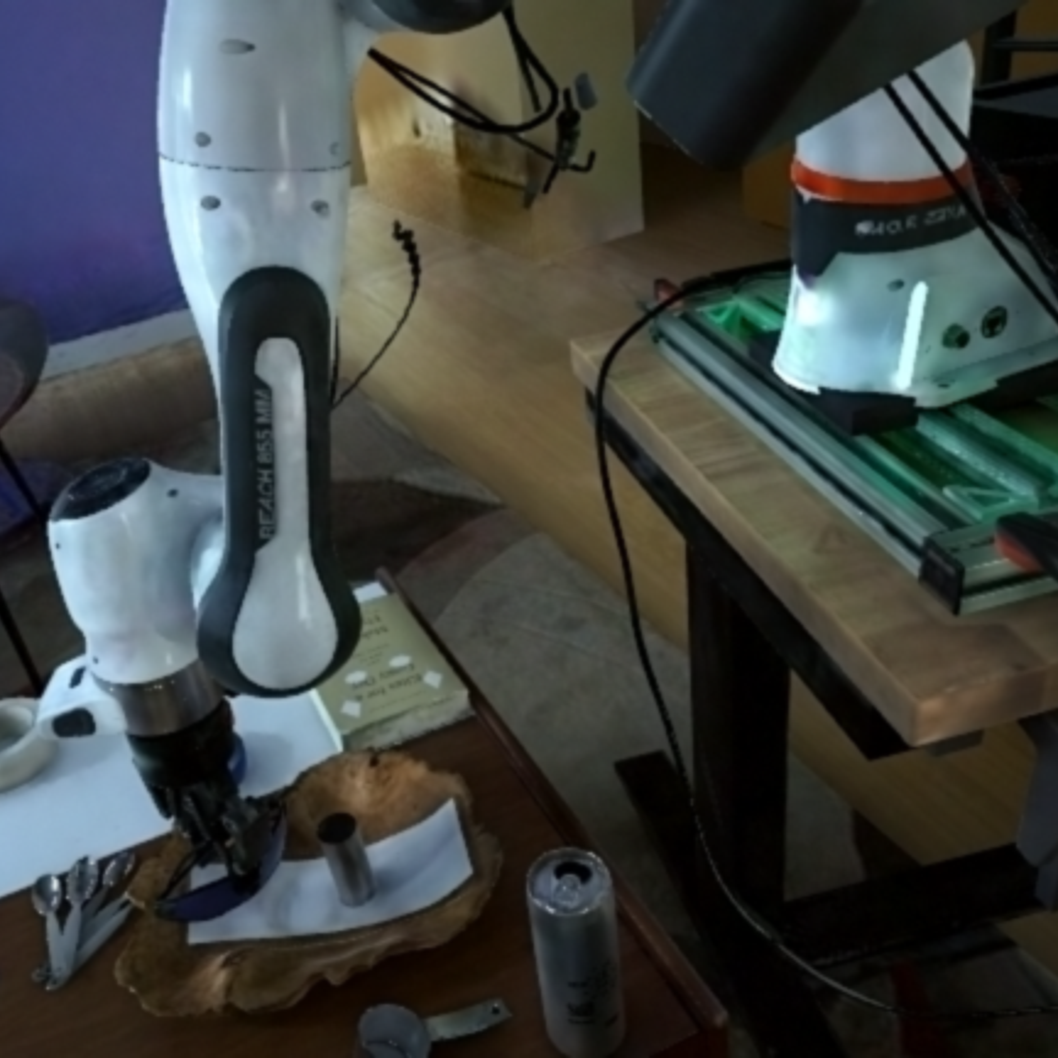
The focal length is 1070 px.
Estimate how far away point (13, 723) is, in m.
1.171
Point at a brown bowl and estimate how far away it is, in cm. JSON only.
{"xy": [277, 971], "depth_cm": 81.7}
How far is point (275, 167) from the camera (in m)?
0.572
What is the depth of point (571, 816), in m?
0.931
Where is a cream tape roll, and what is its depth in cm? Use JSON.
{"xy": [3, 765], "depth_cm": 108.4}
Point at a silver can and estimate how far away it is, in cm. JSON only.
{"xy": [589, 914], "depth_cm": 67.4}
